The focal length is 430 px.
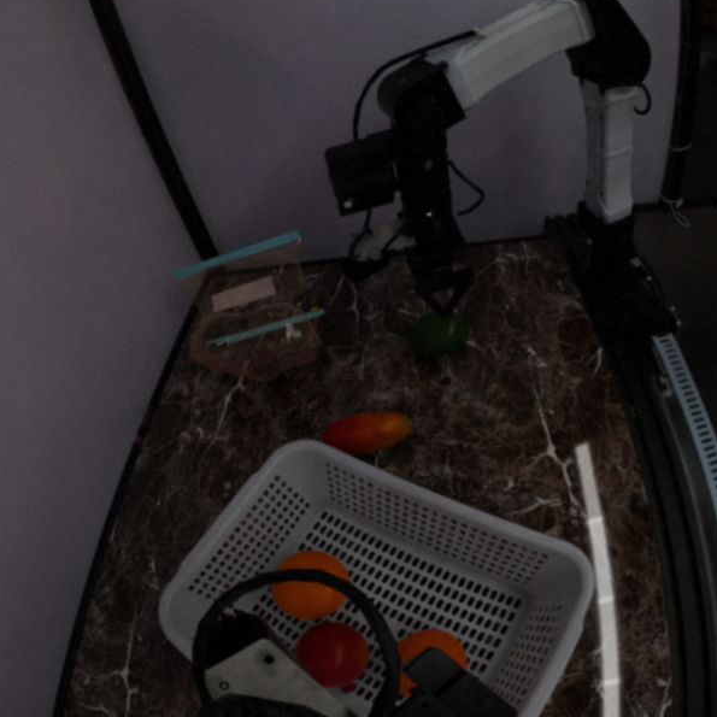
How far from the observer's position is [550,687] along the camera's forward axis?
0.256 m

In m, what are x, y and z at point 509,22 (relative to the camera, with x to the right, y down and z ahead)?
(0.153, -0.310, 0.297)

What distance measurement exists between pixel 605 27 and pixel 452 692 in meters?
0.528

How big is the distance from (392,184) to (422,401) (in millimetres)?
302

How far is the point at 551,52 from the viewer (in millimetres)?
313

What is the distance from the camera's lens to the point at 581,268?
635mm

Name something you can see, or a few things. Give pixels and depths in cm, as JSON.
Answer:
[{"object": "red fake food", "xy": [327, 648], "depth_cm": 33.8}, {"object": "green fake food", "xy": [451, 328], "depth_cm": 57.5}, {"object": "grey plastic basket", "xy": [574, 572], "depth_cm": 32.2}, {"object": "clear zip top bag", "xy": [221, 346], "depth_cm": 55.8}]

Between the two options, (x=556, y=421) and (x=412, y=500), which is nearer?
(x=412, y=500)

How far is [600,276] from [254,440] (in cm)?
57.3

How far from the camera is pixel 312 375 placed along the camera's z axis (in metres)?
0.648

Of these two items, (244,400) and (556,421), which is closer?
(556,421)

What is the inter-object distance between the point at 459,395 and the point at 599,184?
340 millimetres

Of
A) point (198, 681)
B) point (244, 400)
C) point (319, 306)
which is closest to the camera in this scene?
point (198, 681)

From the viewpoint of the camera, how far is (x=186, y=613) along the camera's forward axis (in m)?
0.369

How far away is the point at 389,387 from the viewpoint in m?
0.608

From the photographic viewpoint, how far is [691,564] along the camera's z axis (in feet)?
1.186

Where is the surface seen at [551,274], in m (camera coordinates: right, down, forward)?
(0.335, -0.133, 0.676)

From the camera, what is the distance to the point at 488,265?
0.720 m
